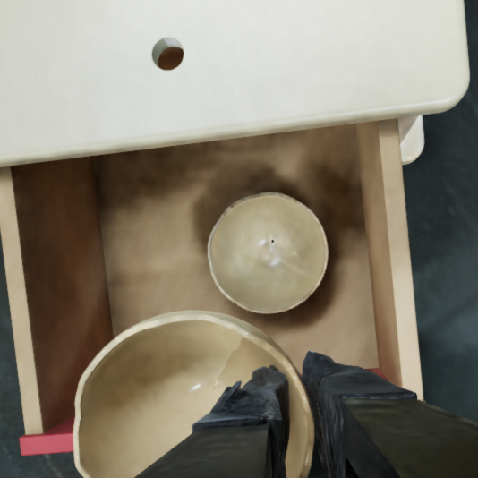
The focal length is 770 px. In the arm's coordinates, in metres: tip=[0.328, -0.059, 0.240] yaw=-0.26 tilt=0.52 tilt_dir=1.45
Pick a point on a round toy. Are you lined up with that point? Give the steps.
Round toy: at (268, 245)
Going straight down, the gripper lands at: (304, 322)
Gap right in the image ≈ -0.012 m
Gap up in the image ≈ 0.031 m
Image right, in the arm's axes = (cos(yaw), sin(yaw)) = (cos(-0.26), sin(-0.26)) = (0.966, -0.257)
Image up, in the arm's axes = (-sin(yaw), cos(yaw)) = (0.257, 0.966)
Move = gap right · image right + gap up · image up = -0.012 · (0.966, -0.257) + 0.031 · (0.257, 0.966) = (-0.004, 0.033) m
Target = tip + move = (0.328, -0.059) + (-0.004, 0.033) = (0.324, -0.026) m
Length of the move = √((-0.004)² + 0.033²) = 0.033 m
Lined up (within 0.02 m)? 0.033 ≥ 0.02, so no
